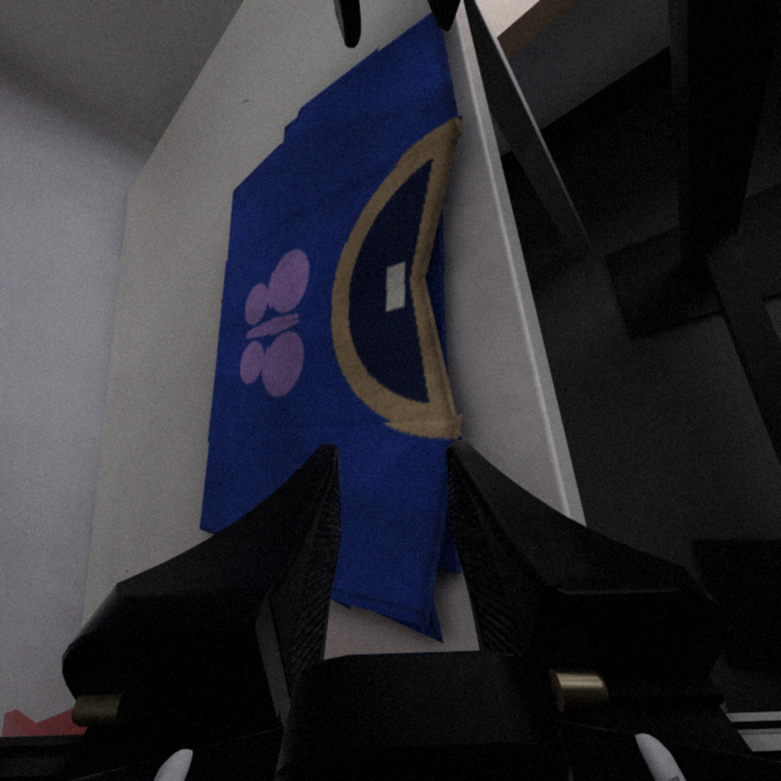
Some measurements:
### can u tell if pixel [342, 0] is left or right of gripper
left

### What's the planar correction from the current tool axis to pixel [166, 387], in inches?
left by 9.2 in; down by 3.0 in

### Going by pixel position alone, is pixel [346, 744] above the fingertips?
no

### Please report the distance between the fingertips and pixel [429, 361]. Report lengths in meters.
approximately 0.062 m

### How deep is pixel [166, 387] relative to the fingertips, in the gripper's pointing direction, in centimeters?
approximately 26.0 cm

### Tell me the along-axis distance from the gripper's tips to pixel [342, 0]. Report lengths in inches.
approximately 3.1 in

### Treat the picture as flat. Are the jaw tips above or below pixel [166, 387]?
below

